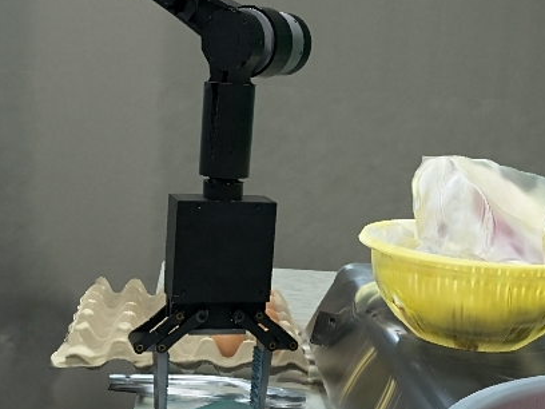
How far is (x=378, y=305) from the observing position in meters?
1.05

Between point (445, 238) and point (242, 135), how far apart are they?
21.9 centimetres

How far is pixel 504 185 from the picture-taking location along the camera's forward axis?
959mm

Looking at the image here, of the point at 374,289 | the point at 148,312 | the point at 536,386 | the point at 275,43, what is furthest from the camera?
the point at 148,312

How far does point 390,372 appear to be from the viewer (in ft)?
2.92

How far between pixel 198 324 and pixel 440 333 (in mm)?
217

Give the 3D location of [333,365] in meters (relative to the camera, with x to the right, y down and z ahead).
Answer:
(0.065, 0.174, 1.070)

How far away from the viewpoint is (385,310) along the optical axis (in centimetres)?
102.9

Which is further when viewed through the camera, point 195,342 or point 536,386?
point 195,342

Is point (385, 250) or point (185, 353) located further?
point (185, 353)

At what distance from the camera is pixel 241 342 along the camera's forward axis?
115.0 centimetres

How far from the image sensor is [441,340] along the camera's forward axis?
90.6 cm

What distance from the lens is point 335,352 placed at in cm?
108.6

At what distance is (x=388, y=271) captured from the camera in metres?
0.90

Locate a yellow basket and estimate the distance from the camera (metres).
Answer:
[490,289], 0.848 metres

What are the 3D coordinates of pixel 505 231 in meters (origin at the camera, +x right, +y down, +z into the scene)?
(0.216, 0.025, 0.930)

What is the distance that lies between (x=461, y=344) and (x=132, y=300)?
535mm

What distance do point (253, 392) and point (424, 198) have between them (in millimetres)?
248
